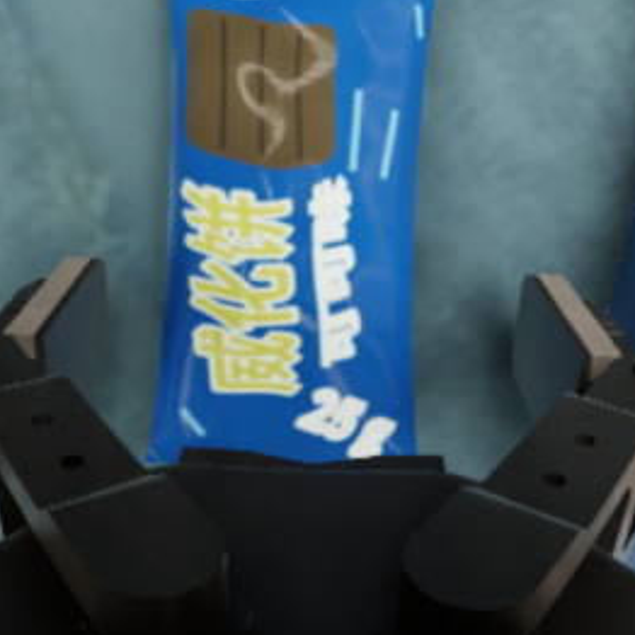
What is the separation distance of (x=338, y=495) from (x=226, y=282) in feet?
0.21

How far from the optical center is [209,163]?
14.1 cm

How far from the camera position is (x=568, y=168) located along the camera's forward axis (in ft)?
0.57

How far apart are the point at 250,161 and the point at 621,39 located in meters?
0.10

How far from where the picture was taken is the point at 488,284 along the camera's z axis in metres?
0.17

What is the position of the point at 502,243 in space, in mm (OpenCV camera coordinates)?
(41, -16, 173)

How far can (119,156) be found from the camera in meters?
0.17

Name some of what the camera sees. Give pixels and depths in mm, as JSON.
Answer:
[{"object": "blue cookie packet", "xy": [299, 277], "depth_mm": 142}]

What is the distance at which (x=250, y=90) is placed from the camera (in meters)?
0.14

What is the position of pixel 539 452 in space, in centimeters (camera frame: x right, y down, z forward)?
(2.4, 1.5, 8.3)

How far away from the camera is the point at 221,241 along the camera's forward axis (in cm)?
14.0

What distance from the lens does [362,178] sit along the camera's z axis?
145 millimetres

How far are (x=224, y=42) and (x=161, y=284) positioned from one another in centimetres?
5.6

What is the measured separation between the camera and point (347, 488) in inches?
3.40
